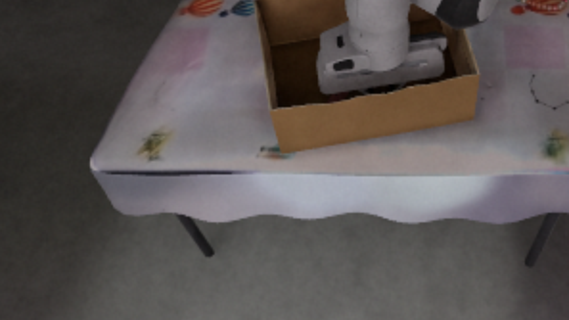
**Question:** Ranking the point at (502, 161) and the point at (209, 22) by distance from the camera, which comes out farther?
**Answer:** the point at (209, 22)

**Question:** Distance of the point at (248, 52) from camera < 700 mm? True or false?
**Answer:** false

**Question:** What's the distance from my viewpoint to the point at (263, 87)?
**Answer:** around 1121 mm

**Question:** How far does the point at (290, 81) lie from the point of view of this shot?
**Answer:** around 1115 mm

